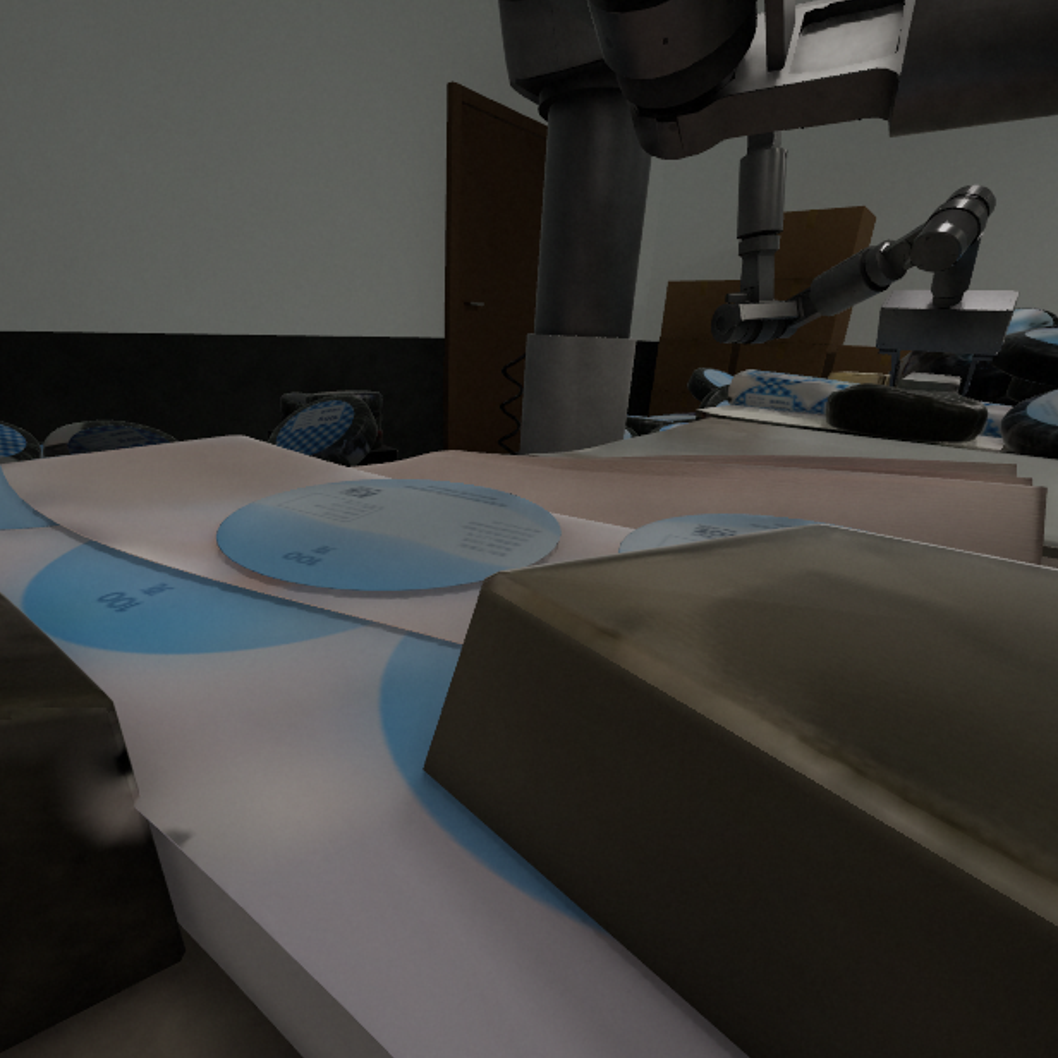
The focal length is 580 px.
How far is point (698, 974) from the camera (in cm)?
8.0
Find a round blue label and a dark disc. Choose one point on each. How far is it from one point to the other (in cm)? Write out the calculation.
Round blue label: pixel (443, 521), depth ≈ 26.6 cm
Dark disc: pixel (930, 423), depth ≈ 78.5 cm
Difference across the image ≈ 64.1 cm
Depth difference = 78.5 - 26.6 = 51.9 cm
Distance = √(difference across the image² + depth difference²) = √(64.1² + 51.9²) = 82.5 cm
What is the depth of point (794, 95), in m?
0.288
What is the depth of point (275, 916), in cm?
9.3
